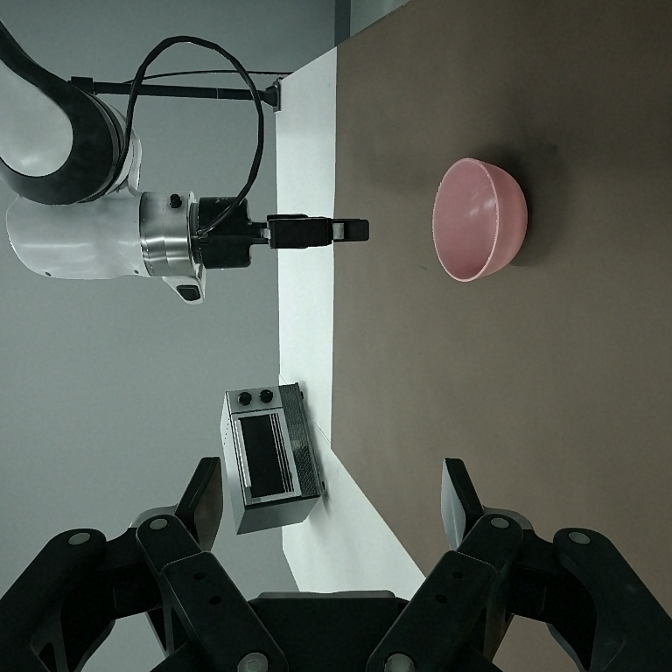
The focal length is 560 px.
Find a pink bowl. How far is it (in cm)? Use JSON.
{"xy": [480, 215], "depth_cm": 60.4}
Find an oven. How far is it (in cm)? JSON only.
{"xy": [260, 426], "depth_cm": 132.5}
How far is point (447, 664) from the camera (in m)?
0.10
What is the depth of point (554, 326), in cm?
52.6
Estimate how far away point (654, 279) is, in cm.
41.9
